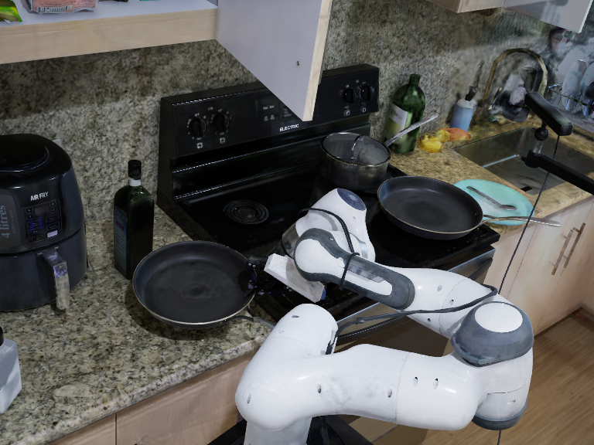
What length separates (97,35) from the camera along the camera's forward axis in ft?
4.248

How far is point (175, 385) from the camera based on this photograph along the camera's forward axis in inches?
57.03

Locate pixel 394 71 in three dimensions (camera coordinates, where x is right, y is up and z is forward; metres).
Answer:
(0.335, 0.523, 2.356)

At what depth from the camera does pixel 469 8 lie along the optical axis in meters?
1.959

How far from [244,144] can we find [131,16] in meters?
0.706

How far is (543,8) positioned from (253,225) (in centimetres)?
105.5

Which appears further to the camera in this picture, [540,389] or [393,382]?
[540,389]

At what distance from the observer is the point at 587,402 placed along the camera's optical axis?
285.2cm

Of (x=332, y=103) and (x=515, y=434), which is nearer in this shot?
(x=332, y=103)

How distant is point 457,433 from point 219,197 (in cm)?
138.5

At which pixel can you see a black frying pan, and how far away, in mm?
(179, 291), 1548 mm

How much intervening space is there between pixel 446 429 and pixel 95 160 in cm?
116.2

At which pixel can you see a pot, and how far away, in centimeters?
[356,177], 203.2 centimeters

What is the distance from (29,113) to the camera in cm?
158.5

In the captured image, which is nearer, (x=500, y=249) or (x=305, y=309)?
(x=305, y=309)

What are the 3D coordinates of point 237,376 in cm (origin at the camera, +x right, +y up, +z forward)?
(-14.3, -37.3, 165.0)

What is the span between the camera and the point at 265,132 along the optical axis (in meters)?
1.965

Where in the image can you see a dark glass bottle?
(136, 232)

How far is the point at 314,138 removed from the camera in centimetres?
214.0

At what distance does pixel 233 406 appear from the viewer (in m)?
1.706
